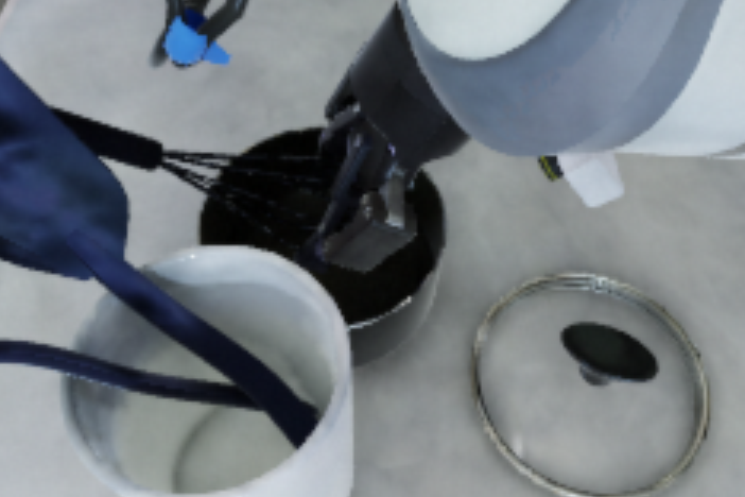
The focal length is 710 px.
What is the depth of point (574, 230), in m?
0.579
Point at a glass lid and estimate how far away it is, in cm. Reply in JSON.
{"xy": [612, 393], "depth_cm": 47.6}
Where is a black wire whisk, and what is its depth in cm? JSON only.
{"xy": [141, 151], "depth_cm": 38.5}
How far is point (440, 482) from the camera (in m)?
0.465
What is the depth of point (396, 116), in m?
0.351
